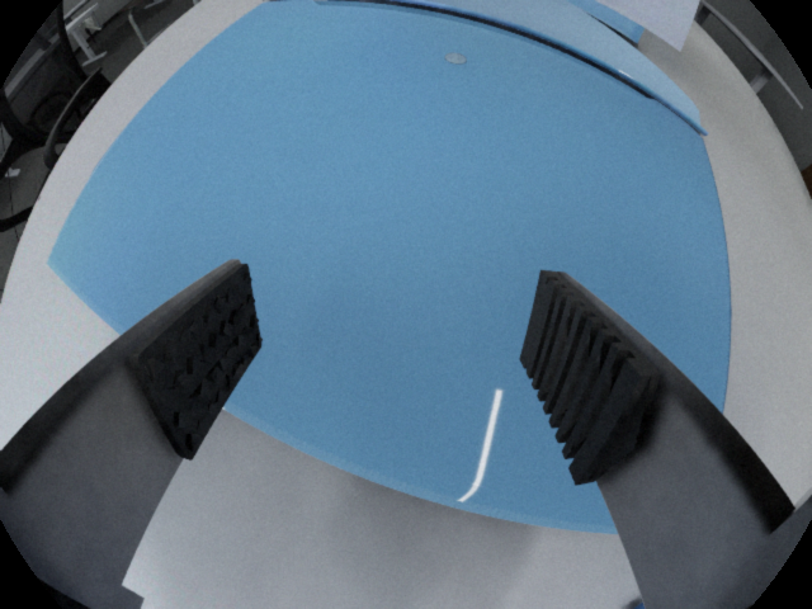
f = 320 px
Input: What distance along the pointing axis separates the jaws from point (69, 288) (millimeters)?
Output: 19 mm
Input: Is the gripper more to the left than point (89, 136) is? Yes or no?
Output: no
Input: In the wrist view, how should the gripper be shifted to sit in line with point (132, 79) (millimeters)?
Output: 203 mm to the left, 128 mm up
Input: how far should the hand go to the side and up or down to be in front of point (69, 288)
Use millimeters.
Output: 158 mm to the left, 0 mm up
